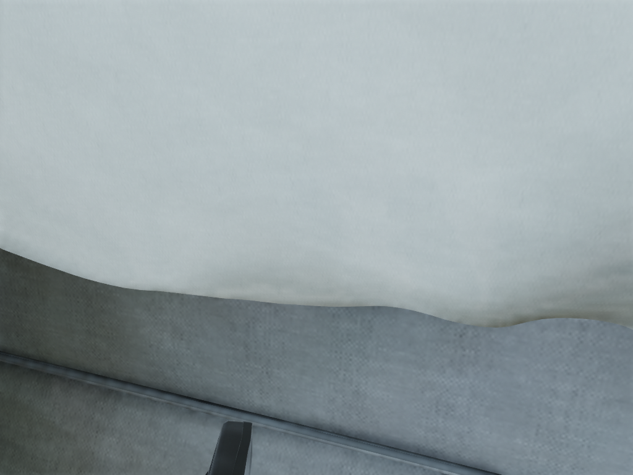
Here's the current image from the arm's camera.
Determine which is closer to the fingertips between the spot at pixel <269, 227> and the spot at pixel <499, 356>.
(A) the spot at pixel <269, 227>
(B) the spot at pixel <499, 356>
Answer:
A
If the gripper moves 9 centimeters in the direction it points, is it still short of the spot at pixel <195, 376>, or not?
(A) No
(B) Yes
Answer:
B
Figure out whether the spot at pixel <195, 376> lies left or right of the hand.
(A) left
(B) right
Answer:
A
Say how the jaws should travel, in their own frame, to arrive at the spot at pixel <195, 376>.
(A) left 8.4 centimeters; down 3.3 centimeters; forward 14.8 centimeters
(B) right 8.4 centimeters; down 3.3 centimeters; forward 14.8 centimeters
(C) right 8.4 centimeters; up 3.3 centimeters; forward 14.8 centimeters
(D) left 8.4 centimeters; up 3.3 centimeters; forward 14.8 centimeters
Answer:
A
